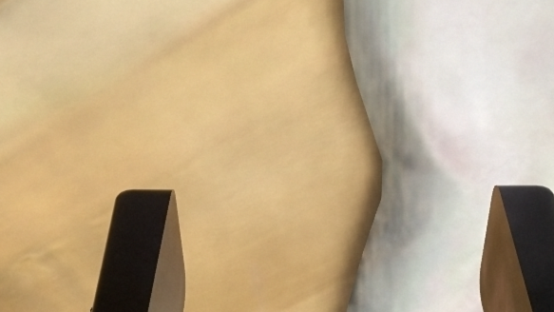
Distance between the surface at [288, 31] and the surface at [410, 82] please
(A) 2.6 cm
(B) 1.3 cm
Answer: A
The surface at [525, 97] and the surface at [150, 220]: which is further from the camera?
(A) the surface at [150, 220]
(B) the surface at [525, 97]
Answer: B
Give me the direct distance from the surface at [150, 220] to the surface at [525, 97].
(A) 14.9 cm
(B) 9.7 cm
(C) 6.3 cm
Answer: B
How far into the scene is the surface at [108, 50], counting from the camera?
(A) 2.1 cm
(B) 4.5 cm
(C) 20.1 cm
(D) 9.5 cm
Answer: C
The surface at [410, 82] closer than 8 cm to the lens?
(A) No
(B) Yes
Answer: A
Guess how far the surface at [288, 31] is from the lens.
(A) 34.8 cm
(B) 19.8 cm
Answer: B
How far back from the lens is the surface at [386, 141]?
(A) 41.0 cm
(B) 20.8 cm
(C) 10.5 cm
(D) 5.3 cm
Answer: B
